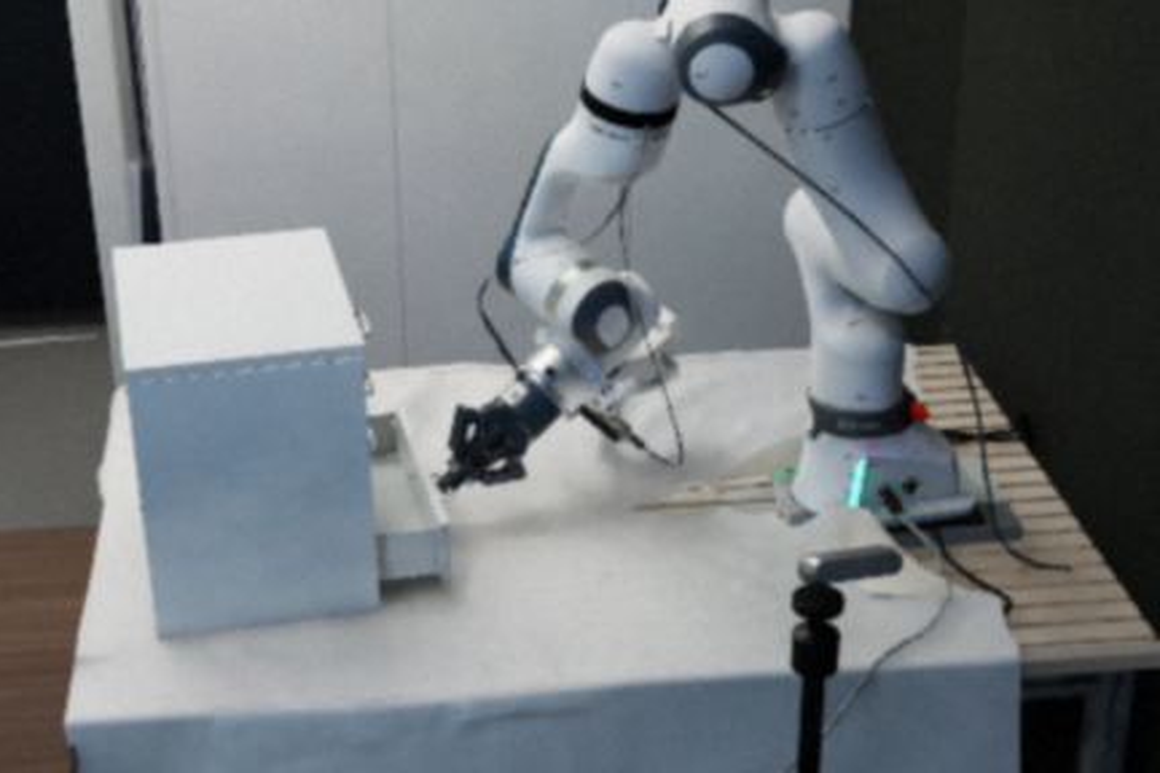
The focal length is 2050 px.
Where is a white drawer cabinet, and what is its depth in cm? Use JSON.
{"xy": [237, 462], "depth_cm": 225.6}
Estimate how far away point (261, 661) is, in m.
2.291
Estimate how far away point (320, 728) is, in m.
2.221
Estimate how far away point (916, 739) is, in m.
2.294
